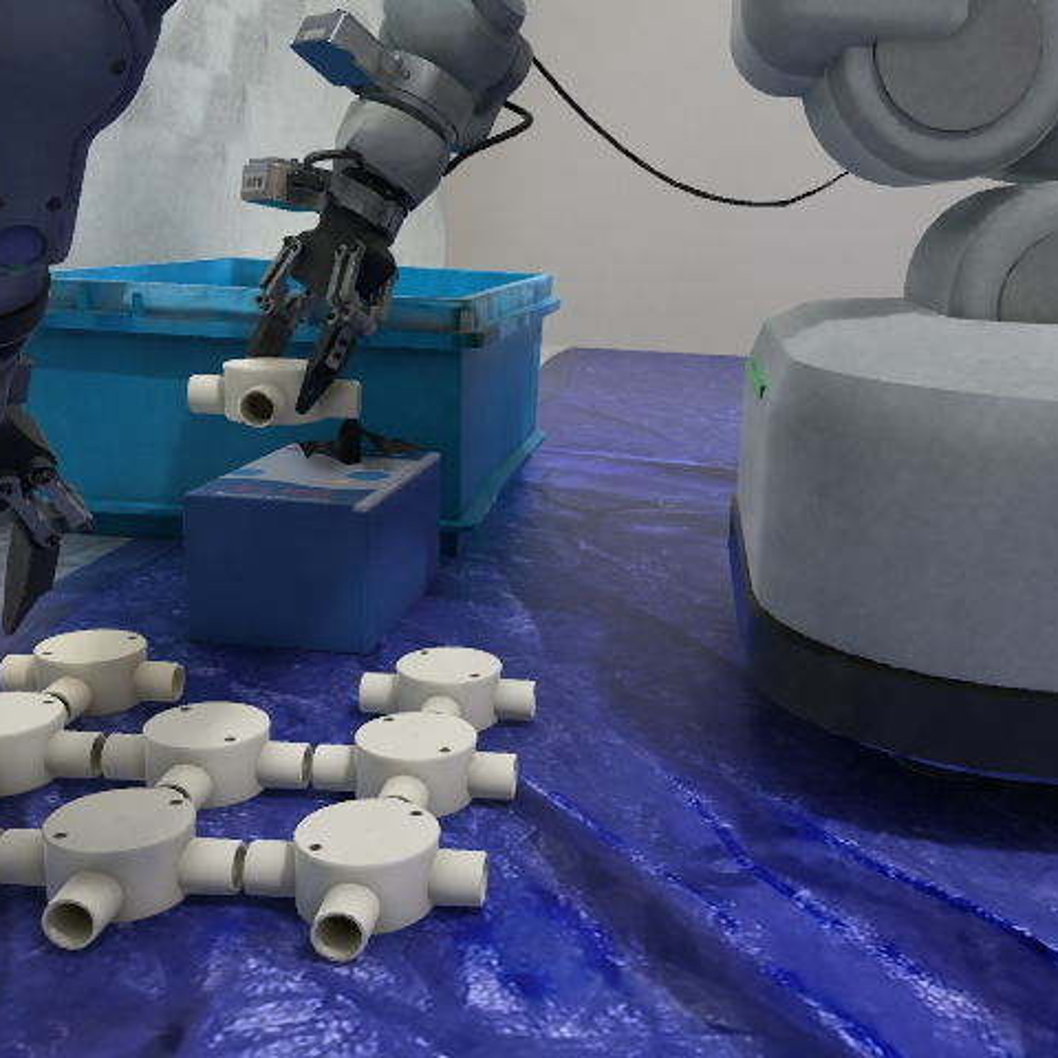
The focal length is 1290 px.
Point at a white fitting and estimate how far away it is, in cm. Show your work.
Position in the image: (232, 395)
Endpoints: (187, 397), (361, 385)
Apparent size = sqrt((361 - 187)^2 + (397 - 385)^2) = 174 px
Physical size: about 11.3 cm
Distance = focal length * physical size / apparent size = 1290 * 11.3 / 174 = 83.8 cm
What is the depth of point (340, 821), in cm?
60.3
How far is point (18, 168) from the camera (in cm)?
36.3
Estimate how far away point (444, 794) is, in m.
0.686
